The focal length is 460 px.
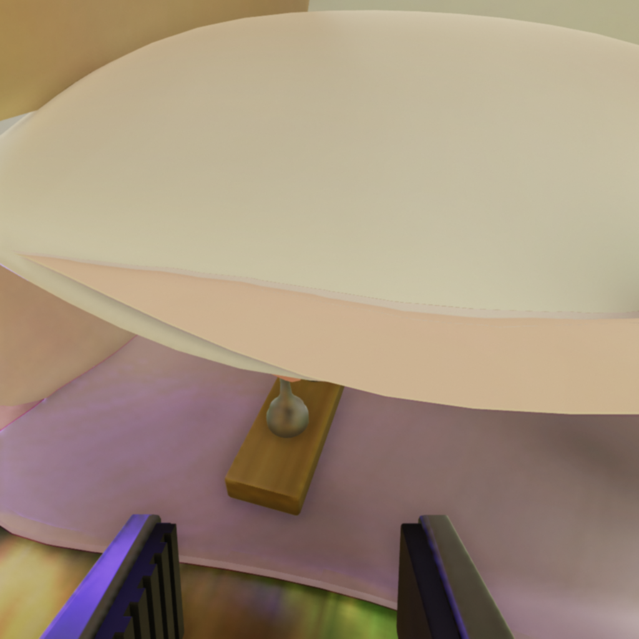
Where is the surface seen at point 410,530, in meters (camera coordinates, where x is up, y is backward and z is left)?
(-0.032, -0.068, -0.014)

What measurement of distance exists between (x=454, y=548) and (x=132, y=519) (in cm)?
4.8

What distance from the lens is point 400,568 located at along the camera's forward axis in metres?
0.071

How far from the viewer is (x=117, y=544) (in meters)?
0.064

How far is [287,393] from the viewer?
10.8 centimetres

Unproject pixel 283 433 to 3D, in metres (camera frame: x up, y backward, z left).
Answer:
(-0.028, -0.111, 0.009)

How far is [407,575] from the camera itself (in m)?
0.065

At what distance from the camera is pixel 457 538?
6.6cm

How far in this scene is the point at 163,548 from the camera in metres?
0.065

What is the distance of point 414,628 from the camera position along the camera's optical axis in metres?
0.061

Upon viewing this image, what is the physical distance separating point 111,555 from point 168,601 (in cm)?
1.2

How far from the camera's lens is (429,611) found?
54mm
